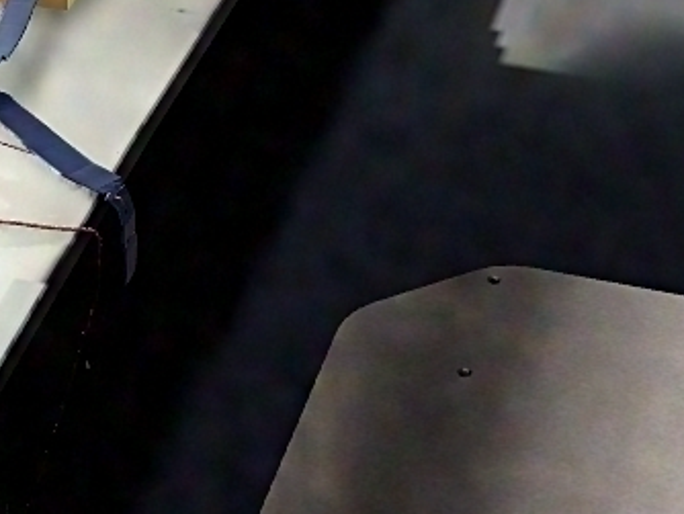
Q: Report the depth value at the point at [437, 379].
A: I'd estimate 179 centimetres.
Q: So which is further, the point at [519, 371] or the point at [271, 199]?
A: The point at [271, 199] is the farther one.
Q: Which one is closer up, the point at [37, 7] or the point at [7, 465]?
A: The nearer one is the point at [37, 7].
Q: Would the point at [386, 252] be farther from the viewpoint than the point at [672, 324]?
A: Yes
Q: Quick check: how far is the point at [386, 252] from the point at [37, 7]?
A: Estimated: 118 centimetres.
